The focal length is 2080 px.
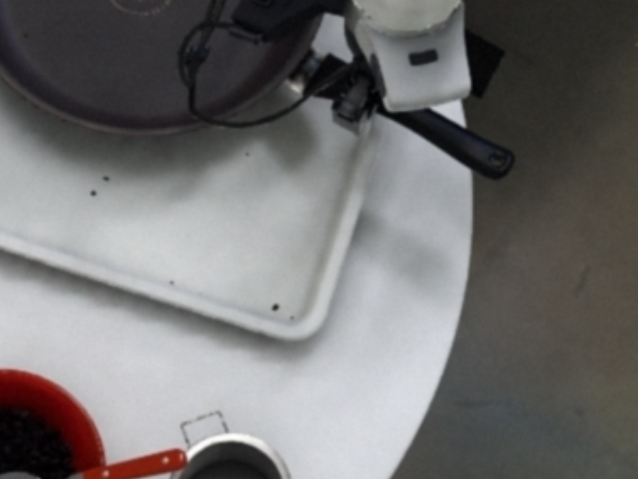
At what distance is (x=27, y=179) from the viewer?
173.7 cm

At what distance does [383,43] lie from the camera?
1.502 metres

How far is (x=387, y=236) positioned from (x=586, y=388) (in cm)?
79.9

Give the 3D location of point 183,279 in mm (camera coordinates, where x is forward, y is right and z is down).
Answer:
(1719, -112, 33)

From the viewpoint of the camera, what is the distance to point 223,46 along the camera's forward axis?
5.853ft

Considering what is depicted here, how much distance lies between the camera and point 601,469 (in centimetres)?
245.2

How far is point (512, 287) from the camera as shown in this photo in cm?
251.8

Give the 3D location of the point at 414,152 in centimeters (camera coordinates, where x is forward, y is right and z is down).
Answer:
(177.7, 8.1, -7.4)

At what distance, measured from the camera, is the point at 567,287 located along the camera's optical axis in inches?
99.32

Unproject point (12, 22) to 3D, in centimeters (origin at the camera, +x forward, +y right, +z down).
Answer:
(177.5, -25.8, -18.2)

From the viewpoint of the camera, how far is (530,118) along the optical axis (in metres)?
2.590

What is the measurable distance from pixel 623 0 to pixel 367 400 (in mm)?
1099

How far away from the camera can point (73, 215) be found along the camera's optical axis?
5.675 ft

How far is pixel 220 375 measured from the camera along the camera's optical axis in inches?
66.98
